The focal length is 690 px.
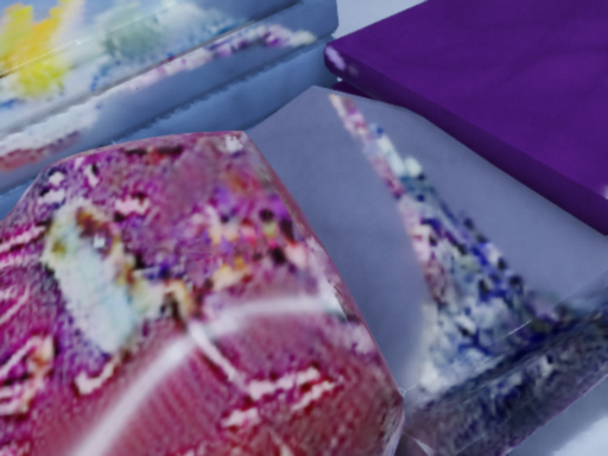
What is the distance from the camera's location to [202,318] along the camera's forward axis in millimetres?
401

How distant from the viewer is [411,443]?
502 mm

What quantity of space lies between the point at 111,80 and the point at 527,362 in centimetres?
44.2

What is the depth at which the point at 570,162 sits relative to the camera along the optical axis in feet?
1.78

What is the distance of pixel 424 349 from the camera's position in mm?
504

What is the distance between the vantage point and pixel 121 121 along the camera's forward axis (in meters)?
0.68

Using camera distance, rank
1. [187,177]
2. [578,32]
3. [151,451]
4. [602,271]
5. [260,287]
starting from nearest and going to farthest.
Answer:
[151,451] < [260,287] < [187,177] < [602,271] < [578,32]

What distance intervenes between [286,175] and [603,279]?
0.29 meters

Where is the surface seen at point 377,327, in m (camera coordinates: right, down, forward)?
(0.056, 0.076, 0.524)

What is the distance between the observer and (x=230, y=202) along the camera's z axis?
1.539 ft

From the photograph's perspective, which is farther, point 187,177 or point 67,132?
point 67,132

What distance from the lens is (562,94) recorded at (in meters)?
0.61

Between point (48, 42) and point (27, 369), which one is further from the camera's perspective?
point (48, 42)

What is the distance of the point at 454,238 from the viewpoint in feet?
1.84

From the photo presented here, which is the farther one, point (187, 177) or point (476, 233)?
point (476, 233)

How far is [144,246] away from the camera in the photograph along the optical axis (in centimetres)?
43.9

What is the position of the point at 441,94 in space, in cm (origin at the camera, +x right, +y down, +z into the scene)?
(12.7, -12.4, 63.7)

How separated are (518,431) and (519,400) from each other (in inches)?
0.89

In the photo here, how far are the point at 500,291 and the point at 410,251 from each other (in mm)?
80

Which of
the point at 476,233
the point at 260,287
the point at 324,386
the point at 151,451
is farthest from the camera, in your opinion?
the point at 476,233

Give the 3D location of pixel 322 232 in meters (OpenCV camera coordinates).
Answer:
(0.016, 0.004, 0.593)

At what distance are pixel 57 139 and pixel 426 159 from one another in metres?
0.35

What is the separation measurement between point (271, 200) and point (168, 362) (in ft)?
0.46
